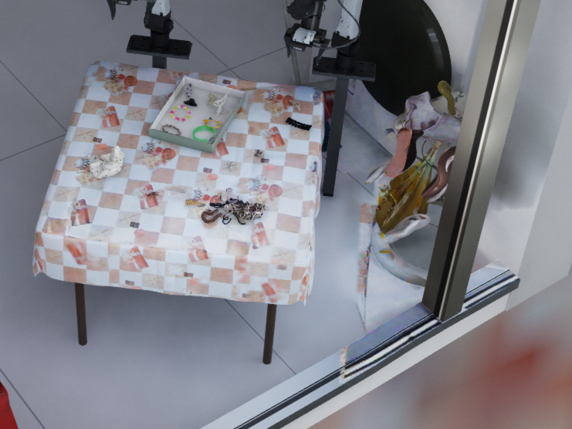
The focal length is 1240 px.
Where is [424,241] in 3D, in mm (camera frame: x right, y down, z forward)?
(487, 93, 4360)

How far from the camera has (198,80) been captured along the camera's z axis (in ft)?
13.143

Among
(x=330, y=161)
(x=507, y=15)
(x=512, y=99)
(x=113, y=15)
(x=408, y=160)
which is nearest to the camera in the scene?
(x=507, y=15)

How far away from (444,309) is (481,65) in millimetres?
895

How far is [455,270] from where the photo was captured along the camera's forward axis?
3.712 meters

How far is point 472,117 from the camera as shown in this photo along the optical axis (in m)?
3.371

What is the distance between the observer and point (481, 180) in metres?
3.471

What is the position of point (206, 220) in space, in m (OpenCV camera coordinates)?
(-0.228, 0.017, 3.573)

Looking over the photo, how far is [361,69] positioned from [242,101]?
0.437 m

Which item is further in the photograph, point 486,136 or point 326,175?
point 326,175

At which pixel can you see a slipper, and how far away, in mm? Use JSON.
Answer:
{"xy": [399, 163], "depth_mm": 3949}

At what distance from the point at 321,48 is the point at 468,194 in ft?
2.038

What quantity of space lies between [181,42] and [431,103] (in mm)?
861

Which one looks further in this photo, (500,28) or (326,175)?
(326,175)

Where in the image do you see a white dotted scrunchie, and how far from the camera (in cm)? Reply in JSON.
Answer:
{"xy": [113, 158], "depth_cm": 369.6}

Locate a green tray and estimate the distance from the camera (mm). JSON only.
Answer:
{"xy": [232, 102], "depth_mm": 3974}

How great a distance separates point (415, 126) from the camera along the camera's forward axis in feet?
13.293

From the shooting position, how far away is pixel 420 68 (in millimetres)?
4242

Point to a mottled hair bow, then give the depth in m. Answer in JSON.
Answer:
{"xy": [244, 209], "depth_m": 3.578}

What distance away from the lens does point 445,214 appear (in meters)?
3.642

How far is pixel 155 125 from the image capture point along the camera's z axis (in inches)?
151.76
